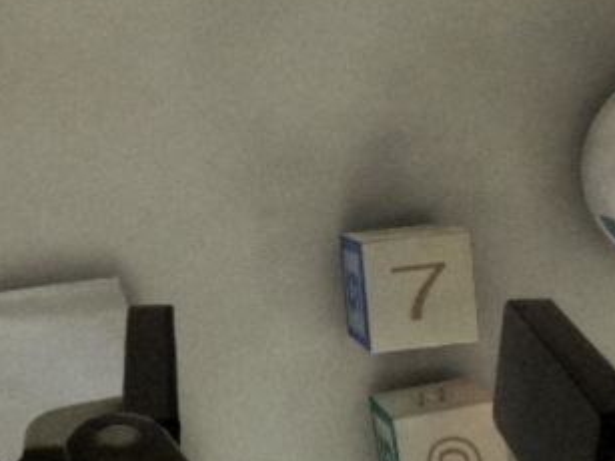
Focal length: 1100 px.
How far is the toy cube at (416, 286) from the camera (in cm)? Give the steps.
True span ~ 3.8 cm
Opposite edges: (344, 293), (474, 281)
Span in pixels = sqrt((474 - 344)**2 + (293 - 281)**2) = 131 px
Depth = focal length * true span / span in pixels = 1100 * 3.8 / 131 = 31.9 cm
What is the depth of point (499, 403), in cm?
17.0
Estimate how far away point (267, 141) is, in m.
0.317
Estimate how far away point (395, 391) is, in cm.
32.3
